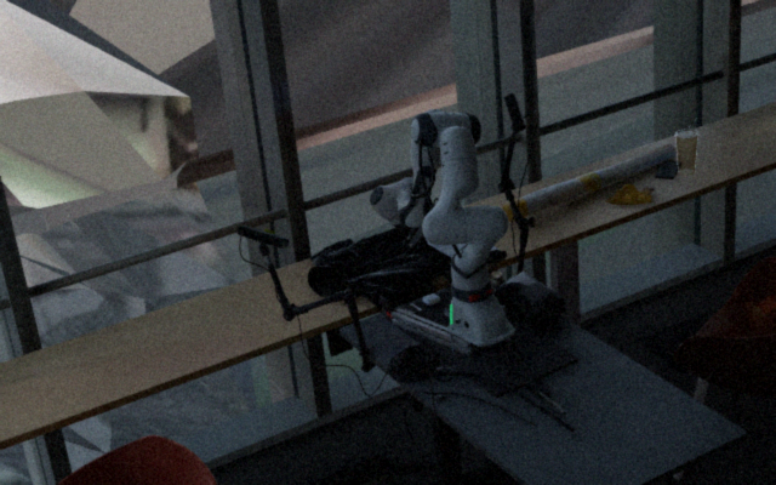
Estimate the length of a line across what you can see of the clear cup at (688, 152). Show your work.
Actual size ≈ 17.5 cm
Endpoints: (686, 128), (690, 174)
Size in pixels = √((690 - 686)² + (174 - 128)²) = 46 px
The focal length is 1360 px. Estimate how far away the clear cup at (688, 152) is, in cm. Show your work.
Distance = focal length × actual size / size in pixels = 1360 × 17.5 / 46 = 517.4 cm
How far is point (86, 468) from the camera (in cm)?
392.0
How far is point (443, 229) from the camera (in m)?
4.028
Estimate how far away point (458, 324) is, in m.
4.173
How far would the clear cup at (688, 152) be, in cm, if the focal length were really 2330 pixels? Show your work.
Distance = focal length × actual size / size in pixels = 2330 × 17.5 / 46 = 886.4 cm
